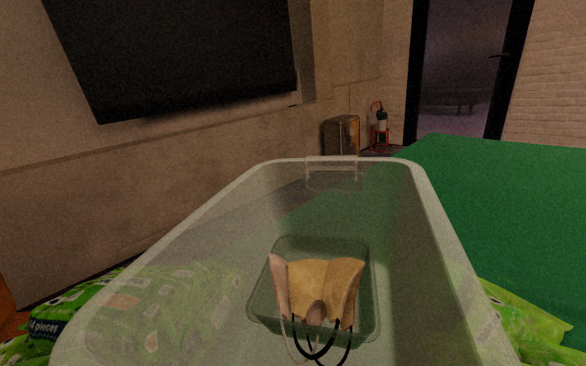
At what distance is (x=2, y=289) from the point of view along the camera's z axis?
2.185 ft

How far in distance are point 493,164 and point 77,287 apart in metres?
0.96

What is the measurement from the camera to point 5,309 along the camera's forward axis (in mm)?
629

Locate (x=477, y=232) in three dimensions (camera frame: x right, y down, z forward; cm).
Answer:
(33.8, 9.0, 42.7)

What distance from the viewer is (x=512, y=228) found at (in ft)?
1.39

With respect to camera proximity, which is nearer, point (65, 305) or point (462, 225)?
point (65, 305)

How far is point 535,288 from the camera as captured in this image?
0.32m

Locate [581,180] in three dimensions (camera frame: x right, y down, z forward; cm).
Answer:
(66.4, -0.6, 54.2)

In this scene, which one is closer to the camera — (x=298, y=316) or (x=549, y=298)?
(x=298, y=316)

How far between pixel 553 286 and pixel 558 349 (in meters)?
0.13

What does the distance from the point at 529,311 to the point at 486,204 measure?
28.0 cm

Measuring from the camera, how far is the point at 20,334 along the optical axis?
27.13 inches

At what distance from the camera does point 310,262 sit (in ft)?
1.18

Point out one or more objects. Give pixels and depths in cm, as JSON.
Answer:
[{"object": "pale beige mask", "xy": [282, 300], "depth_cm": 27.8}]

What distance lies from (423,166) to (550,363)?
0.57 meters

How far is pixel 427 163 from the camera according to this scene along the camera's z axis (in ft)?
2.40

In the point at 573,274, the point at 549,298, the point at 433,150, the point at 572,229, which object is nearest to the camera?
the point at 549,298

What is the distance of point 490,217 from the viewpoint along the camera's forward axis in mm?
461
